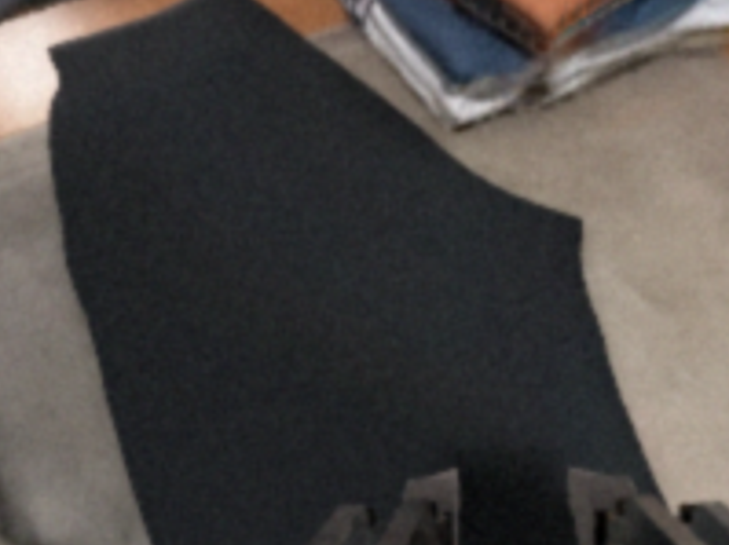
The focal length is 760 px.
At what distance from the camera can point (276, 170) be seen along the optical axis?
15.50 inches

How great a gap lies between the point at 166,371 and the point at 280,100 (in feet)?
0.53

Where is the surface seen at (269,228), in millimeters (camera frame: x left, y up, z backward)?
(43, 21, -375)

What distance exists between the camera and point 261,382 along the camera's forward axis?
33.2 cm

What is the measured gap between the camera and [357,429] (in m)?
0.32

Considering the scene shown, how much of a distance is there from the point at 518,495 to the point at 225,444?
0.398 ft

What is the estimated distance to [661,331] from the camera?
33.7 centimetres

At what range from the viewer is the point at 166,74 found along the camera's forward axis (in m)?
0.43

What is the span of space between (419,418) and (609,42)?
22.2 cm

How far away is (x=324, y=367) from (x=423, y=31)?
176 millimetres

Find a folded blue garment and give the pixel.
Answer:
(426,12)

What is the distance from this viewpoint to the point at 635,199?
0.38m

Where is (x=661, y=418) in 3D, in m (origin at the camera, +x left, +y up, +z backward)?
(-0.131, -0.064, -0.314)

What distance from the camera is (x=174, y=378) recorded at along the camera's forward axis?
1.103 feet

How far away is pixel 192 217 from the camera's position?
38.1 cm
